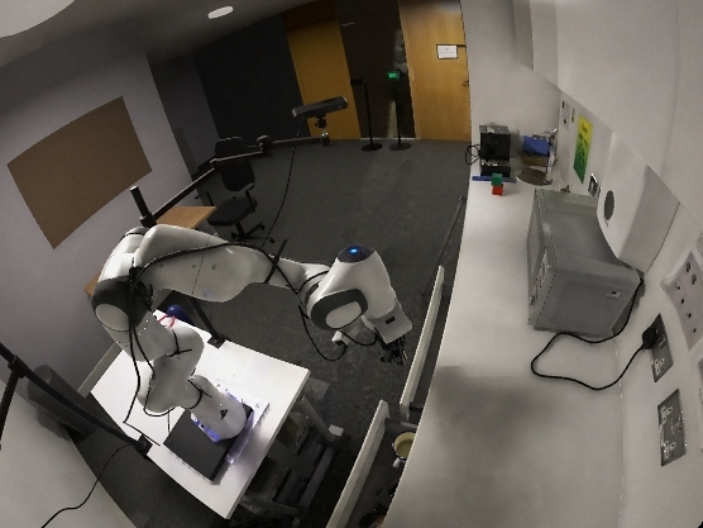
Quick one: depth of the grey microwave at 573,250? Tell me briefly. 0.667 metres, roughly.
What's the camera's distance to the spot at pixel 411,280? Tell me briefly. About 2.320 metres.
Any idea how far the grey microwave at 573,250 is from the wall socket at 665,356? Tell me briefly. Close to 0.382 metres.
Less than 1 metre between the lens and the spot at pixel 618,301? (yes/no) Yes
What is the distance between the camera and the wall socket at 665,356? Tell me briefly. Looks like 0.393 metres.
Depth of the black coffee maker at 500,139 from the viewer? Tell me briefly. Estimated at 1.454 metres.
What's the range from the camera to the spot at pixel 669,208? Tell me briefly. Somewhere near 0.410 metres.
Tell me how far into the scene the spot at pixel 521,120 sits, measured from the camera. Tell me briefly. Its depth is about 1.531 metres.
